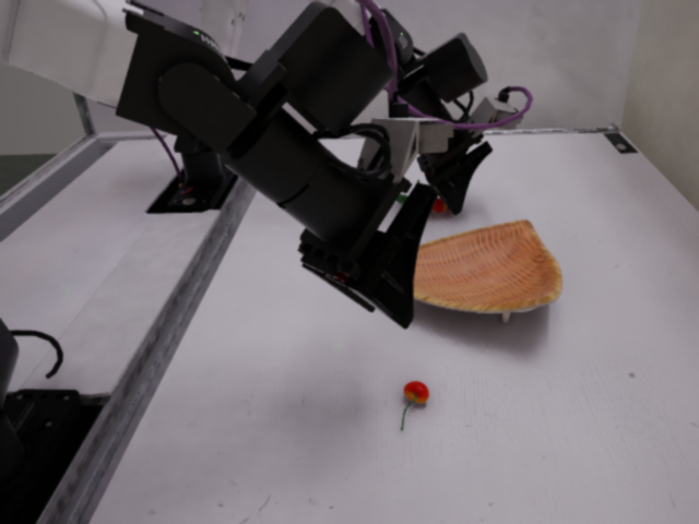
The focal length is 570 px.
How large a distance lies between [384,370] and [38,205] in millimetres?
799

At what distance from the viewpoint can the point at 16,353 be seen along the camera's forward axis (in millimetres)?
458

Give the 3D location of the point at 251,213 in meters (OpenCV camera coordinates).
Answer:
(-0.160, -0.079, 0.926)

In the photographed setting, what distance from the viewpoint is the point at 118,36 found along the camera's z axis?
0.316 metres

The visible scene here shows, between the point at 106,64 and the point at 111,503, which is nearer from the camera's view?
the point at 106,64

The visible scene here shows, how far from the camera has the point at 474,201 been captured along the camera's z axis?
3.016ft

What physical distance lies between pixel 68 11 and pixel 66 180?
934 mm

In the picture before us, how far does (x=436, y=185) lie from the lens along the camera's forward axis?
0.840 m

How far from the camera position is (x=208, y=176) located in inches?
37.98

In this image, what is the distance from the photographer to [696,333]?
2.026 feet

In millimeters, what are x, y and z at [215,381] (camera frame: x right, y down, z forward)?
(-140, 125, 594)

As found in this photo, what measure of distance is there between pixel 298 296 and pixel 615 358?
0.369m

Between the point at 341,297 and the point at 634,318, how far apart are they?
1.120 ft

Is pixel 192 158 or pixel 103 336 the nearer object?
pixel 103 336

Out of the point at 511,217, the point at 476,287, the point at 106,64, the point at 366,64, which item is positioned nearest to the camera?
the point at 106,64

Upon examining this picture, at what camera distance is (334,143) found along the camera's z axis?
46.59 inches

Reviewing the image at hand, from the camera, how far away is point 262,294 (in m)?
0.726

